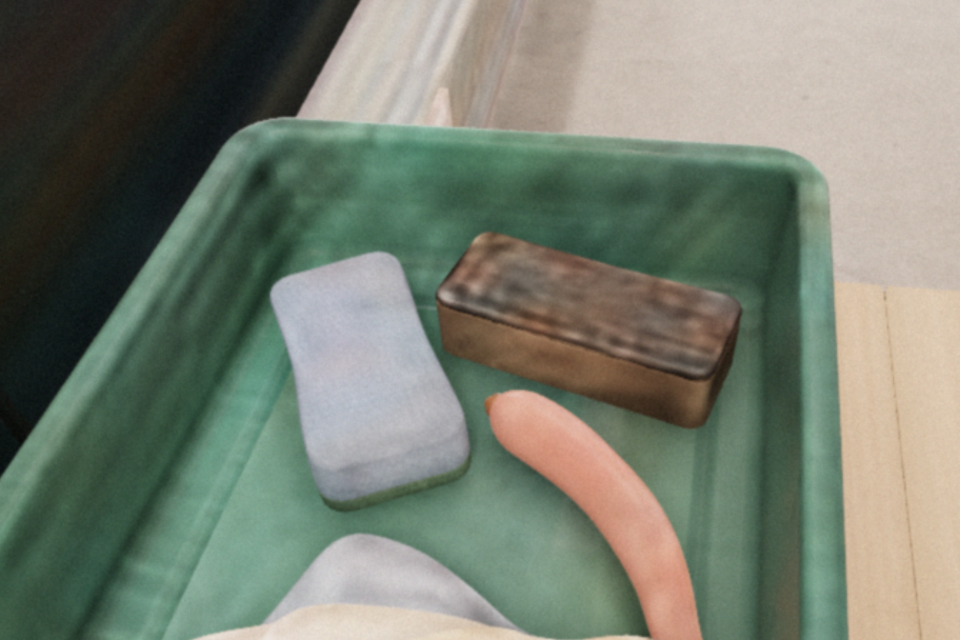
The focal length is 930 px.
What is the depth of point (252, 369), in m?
0.424
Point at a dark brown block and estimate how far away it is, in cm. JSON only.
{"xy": [552, 309], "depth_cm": 38.7}
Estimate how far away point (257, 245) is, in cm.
43.7
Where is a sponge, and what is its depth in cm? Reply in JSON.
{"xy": [400, 440], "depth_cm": 35.2}
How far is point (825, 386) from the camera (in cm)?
30.6
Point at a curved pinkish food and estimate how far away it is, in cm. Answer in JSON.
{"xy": [667, 616], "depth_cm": 31.3}
